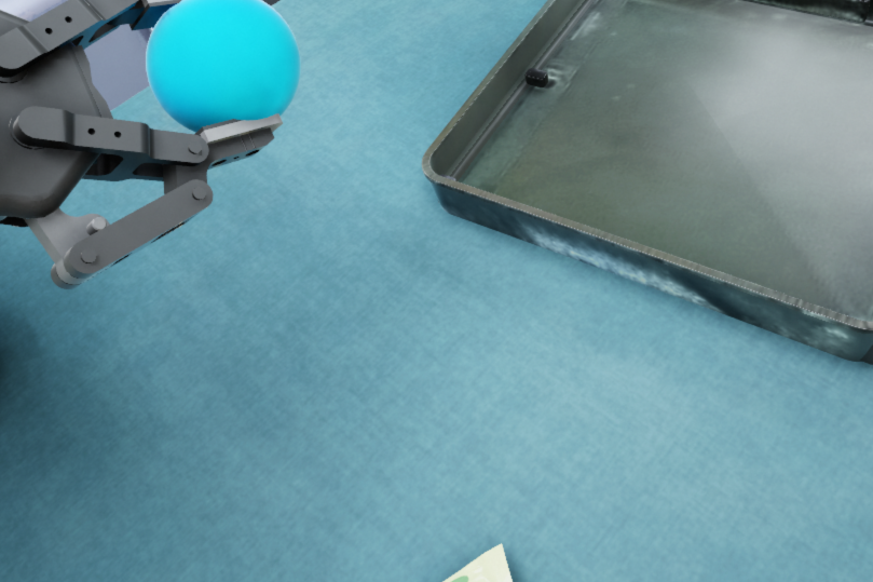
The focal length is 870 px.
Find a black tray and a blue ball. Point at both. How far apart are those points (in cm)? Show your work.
Black tray: at (800, 89), depth ≈ 57.6 cm
Blue ball: at (209, 81), depth ≈ 34.6 cm
Gap in the image plane ≈ 31.3 cm
Depth gap = 57.6 - 34.6 = 23.0 cm
Straight-line distance = sqrt(gap in the image plane^2 + depth gap^2) = sqrt(31.3^2 + 23.0^2) = 38.8 cm
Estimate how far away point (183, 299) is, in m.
0.529
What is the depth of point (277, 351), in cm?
49.5
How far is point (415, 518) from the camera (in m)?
0.419
